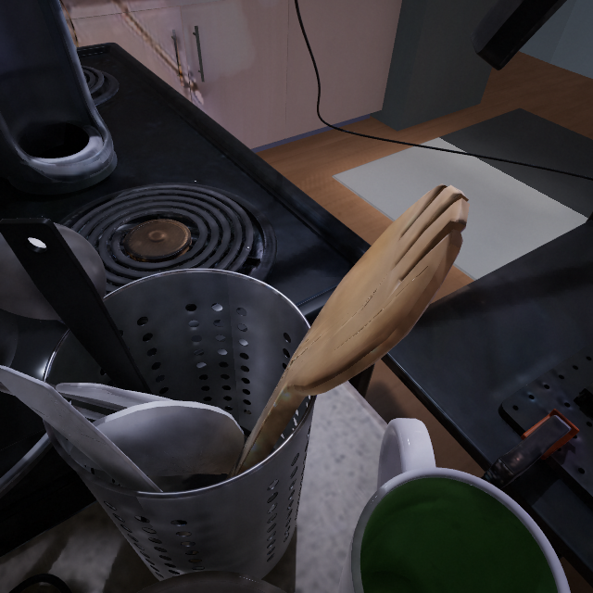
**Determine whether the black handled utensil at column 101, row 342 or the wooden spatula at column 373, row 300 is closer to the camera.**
The wooden spatula.

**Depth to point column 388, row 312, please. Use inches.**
5.2 in.

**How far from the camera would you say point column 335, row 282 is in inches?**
17.0 in.

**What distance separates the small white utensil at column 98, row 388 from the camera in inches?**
6.8 in.

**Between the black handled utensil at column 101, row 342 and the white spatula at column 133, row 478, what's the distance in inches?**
2.6 in.

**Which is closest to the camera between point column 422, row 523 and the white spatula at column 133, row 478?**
The white spatula at column 133, row 478.

